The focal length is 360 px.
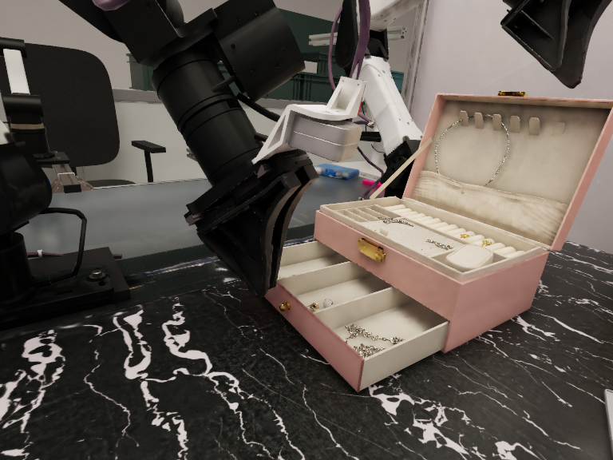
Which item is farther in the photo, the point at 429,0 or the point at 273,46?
the point at 429,0

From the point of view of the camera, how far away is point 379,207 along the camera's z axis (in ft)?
1.744

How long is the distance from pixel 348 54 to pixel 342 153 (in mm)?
543

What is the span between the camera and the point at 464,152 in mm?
529

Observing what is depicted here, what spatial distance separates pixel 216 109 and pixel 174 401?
230 millimetres

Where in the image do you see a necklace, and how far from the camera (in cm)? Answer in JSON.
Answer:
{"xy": [353, 330], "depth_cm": 35.5}

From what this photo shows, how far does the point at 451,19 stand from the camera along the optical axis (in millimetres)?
887

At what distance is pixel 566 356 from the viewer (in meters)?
0.358

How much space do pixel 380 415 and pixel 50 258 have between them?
433mm

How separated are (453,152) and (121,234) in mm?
533

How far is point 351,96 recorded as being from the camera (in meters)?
0.261

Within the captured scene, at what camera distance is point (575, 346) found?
1.232ft

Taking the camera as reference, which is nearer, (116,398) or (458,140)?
(116,398)

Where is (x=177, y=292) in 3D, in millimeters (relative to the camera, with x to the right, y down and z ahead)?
(-153, 74, 422)

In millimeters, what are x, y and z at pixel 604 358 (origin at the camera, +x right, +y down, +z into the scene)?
(301, 130, 359)

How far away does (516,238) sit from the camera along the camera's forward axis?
17.10 inches

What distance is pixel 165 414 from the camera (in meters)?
0.262

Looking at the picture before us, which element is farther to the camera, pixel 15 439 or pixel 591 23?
pixel 591 23

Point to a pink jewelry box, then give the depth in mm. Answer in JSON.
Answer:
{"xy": [516, 228], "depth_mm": 451}
